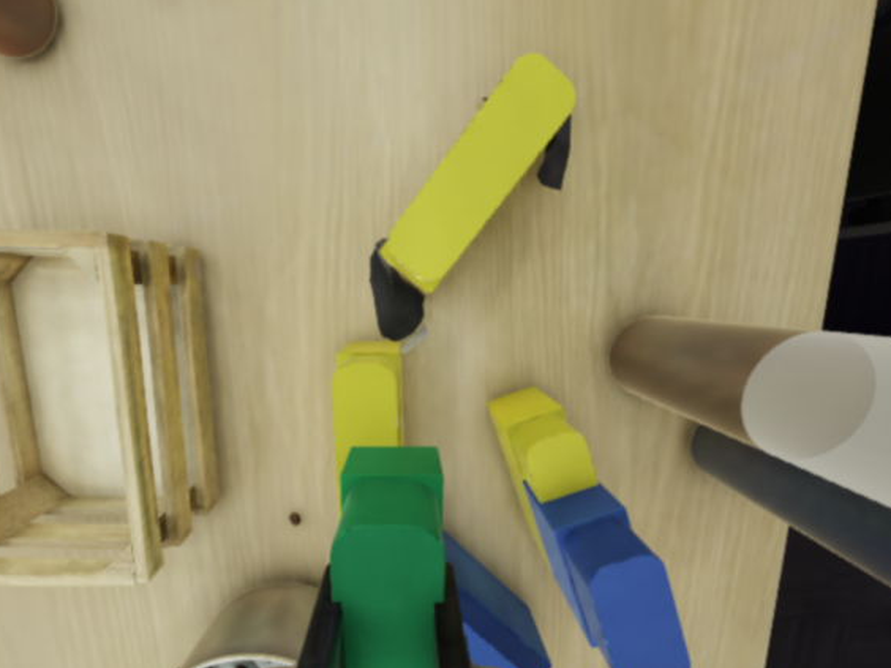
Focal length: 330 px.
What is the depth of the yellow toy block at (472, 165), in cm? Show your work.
Physical size: about 2.8 cm
Edges: (450, 149), (508, 192)
Size in the image = sqrt((508 - 450)^2 + (192 - 149)^2) = 72 px
Depth = focal length * physical size / size in the image = 330 * 2.8 / 72 = 12.8 cm
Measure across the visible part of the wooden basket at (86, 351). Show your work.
Physical size: about 15.9 cm
Edges: (61, 230), (61, 585)
Size in the image = 585 - 230 = 355 px
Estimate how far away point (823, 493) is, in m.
0.143
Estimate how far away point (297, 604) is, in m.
0.203
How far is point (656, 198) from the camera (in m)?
0.188
